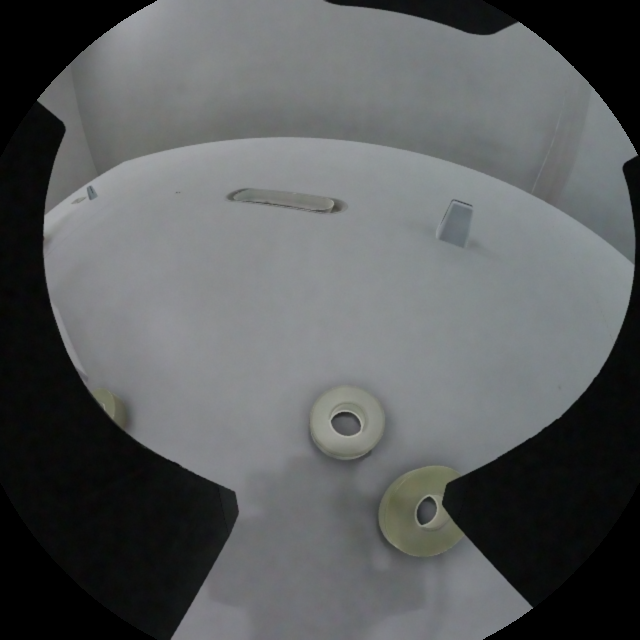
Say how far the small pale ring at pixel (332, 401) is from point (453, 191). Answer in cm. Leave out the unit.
53
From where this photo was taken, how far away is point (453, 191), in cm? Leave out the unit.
44
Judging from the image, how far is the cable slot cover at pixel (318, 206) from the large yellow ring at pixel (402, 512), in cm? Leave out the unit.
42
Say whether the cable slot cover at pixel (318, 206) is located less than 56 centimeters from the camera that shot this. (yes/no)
yes
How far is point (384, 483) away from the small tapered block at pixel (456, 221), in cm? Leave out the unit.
31
